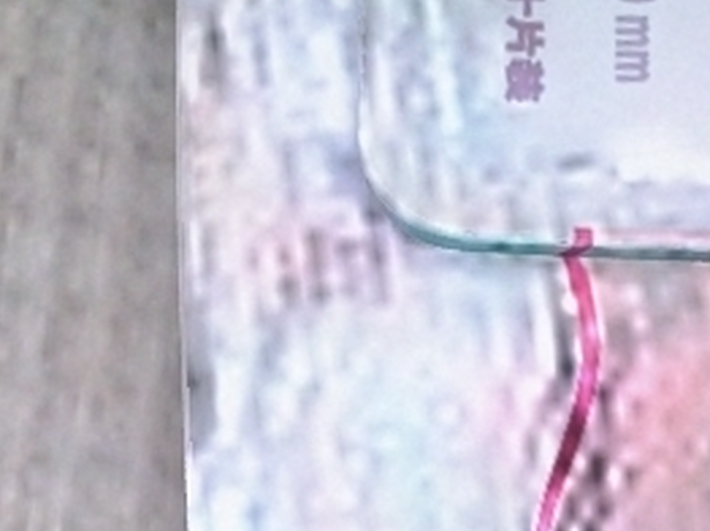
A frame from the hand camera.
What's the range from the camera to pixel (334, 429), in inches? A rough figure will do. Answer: The camera is 7 in from pixel (334, 429).
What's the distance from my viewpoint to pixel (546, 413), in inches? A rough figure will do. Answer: Depth: 7 in.
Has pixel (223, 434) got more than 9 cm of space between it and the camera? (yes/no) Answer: yes
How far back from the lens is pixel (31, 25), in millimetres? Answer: Somewhere near 226 mm.
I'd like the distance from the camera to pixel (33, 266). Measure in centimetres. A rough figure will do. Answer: Roughly 21 cm from the viewpoint.
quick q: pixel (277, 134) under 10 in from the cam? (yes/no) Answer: yes
